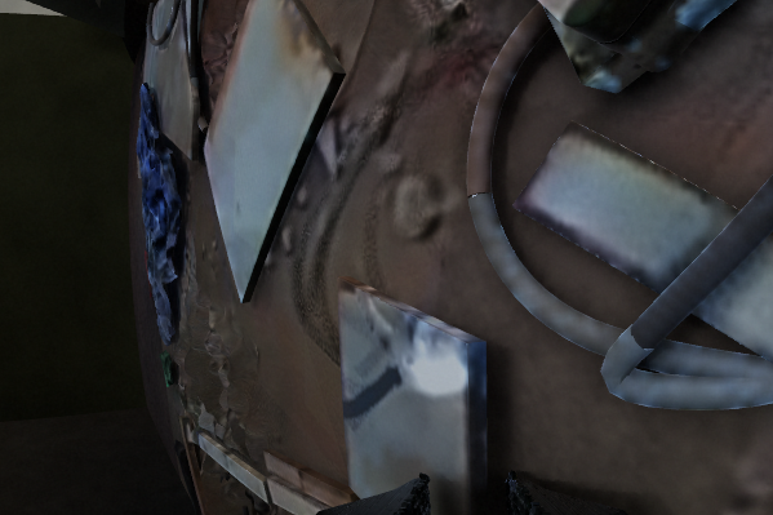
Estimate the sideways and vertical offset of the spot at column 241, row 267 from the gripper's line of sight. Answer in centimeters.
That's 17.5 cm left and 6.0 cm up.

Where's the spot at column 463, row 140 relative to you, gripper frame, all three ways in centimeters?
Approximately 0.2 cm left, 13.2 cm up and 2.3 cm forward.

Tell me the along-axis distance from the gripper's tips to the spot at column 241, row 267. Answer in centimeters.
Looks like 20.4 cm.

